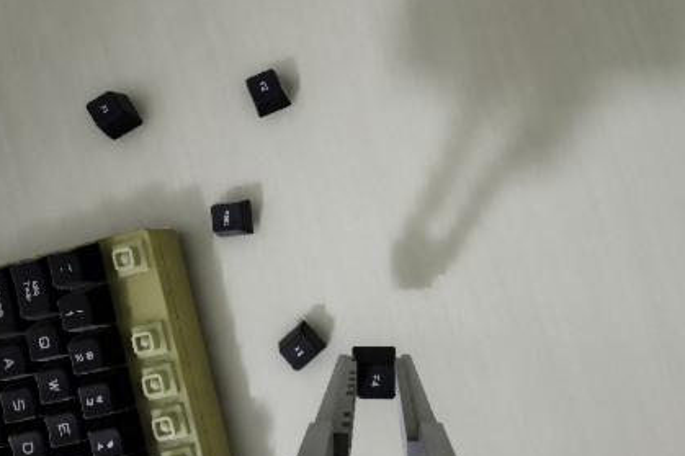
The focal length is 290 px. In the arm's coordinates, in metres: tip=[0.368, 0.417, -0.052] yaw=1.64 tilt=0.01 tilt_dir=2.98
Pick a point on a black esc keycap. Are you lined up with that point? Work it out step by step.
Black esc keycap: pixel (228, 214)
Spot straight below the gripper: (374, 338)
Gap right in the picture ~ -0.070 m
Gap up in the picture ~ 0.063 m
Picture right, in the arm's axes = (cos(yaw), sin(yaw)) = (cos(1.64), sin(1.64)) = (-0.069, 0.998)
Picture up, in the arm's axes = (-sin(yaw), cos(yaw)) = (-0.998, -0.069)
Move = gap right * picture right + gap up * picture up = -0.070 * (-0.069, 0.998) + 0.063 * (-0.998, -0.069) = (-0.058, -0.074) m
Goal = tip + move = (0.368, 0.417) + (-0.058, -0.074) = (0.310, 0.343) m
Length of the move = sqrt((-0.058)**2 + (-0.074)**2) = 0.094 m
Lined up (within 0.02 m)? 0.094 >= 0.02, so no
